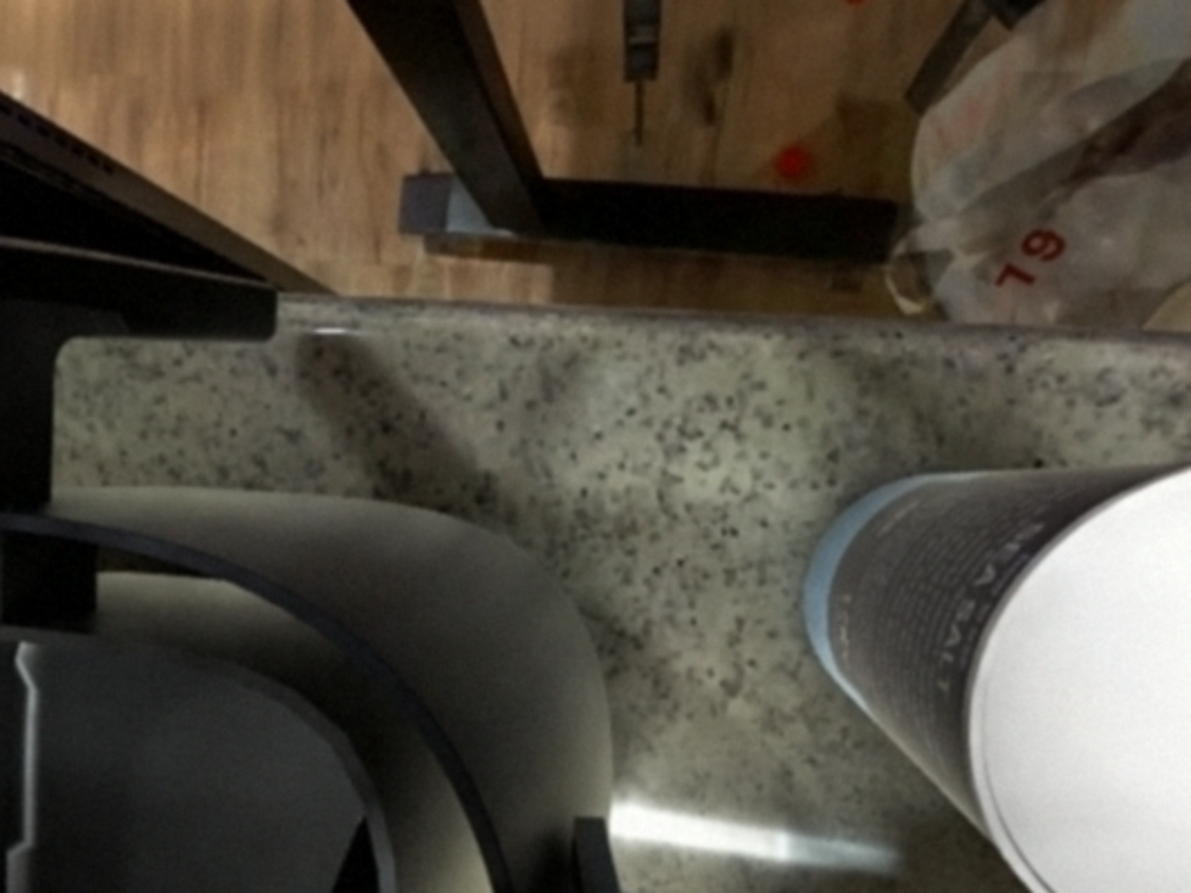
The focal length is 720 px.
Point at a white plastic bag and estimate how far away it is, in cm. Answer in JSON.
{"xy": [1180, 185], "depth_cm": 66.7}
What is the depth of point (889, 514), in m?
0.201
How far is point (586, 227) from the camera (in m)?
0.995
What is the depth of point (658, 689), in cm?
26.5
